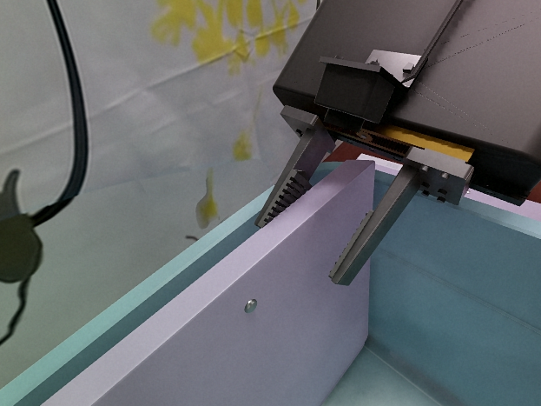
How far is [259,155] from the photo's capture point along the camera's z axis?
44.3 centimetres

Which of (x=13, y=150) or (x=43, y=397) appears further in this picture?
(x=13, y=150)

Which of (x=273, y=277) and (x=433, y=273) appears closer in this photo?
(x=273, y=277)

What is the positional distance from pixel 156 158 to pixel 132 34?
115mm

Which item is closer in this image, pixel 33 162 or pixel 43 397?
pixel 43 397

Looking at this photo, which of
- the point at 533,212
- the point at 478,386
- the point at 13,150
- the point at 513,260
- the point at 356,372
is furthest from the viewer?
the point at 533,212

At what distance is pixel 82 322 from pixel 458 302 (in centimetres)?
37.6

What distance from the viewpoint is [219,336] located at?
12.8 cm

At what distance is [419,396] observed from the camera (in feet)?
0.926

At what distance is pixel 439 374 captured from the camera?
0.267m

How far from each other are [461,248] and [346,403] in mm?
214

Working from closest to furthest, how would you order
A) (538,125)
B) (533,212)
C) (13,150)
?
(538,125) → (13,150) → (533,212)

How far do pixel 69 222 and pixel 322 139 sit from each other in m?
0.245

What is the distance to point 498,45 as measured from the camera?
0.364 ft

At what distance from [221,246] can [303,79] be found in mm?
117

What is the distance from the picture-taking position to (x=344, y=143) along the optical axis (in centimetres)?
66.4

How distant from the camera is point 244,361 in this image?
153 mm

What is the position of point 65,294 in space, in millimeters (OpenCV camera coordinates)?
(-214, 95, 280)

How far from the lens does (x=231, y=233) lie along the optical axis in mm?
185

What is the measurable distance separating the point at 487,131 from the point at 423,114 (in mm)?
25

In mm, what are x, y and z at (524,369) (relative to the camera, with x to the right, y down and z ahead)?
(185, 121, 196)

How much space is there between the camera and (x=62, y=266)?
26.8 cm

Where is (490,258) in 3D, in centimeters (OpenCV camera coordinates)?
(14.2, 3.6, 17.4)
